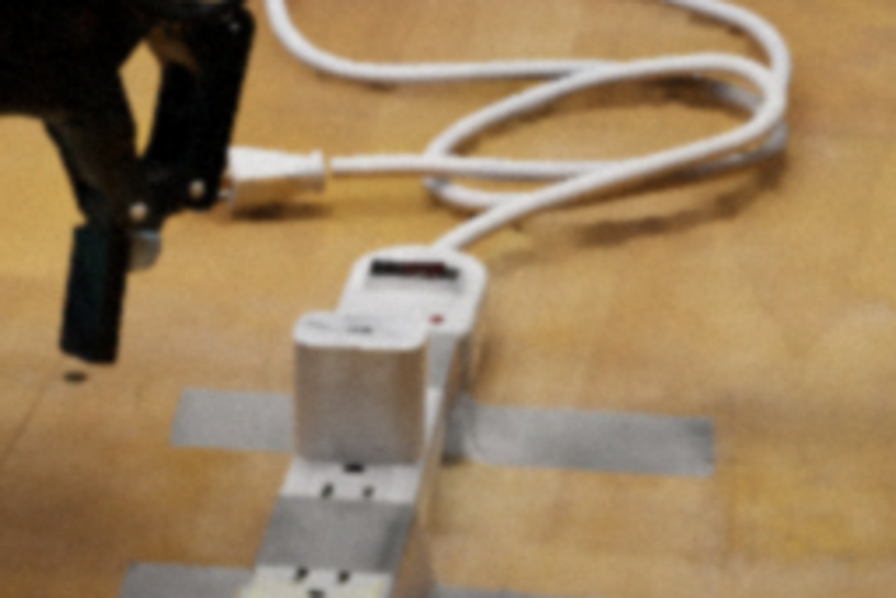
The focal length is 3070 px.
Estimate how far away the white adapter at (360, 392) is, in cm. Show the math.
True size: about 4.8 cm
Edges: (360, 314), (360, 465)
Size in the image = 465 - 314 = 151 px
Distance = focal length * true size / size in the image = 3070 * 4.8 / 151 = 97.6 cm
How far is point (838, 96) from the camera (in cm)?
138.1
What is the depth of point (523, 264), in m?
1.206
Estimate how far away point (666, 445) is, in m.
1.059
